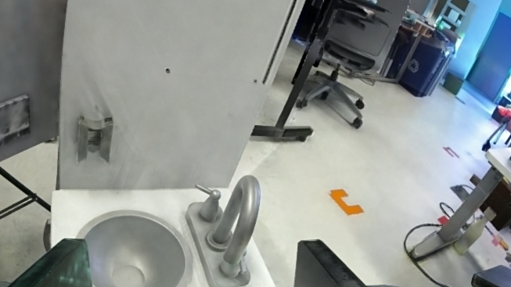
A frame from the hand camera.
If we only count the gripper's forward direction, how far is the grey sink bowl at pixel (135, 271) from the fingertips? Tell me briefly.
Roughly 37.6 cm.

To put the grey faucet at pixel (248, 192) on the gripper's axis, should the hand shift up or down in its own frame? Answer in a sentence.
In gripper coordinates, the vertical direction toward the grey faucet at pixel (248, 192) is down.

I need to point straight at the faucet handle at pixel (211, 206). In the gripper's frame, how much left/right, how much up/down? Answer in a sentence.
The sideways and vertical offset from the gripper's axis to the faucet handle at pixel (211, 206) is 1.3 cm right and 8.3 cm down.

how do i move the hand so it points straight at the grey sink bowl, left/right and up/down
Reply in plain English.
10.1 cm left and 18.4 cm down to line up with the grey sink bowl.

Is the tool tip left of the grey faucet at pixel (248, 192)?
Yes.

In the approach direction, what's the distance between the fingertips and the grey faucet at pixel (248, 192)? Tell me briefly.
About 25.6 cm.

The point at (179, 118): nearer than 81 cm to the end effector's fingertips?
Yes.

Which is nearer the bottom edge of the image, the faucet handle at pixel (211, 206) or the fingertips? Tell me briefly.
The fingertips are closer to the bottom edge than the faucet handle at pixel (211, 206).

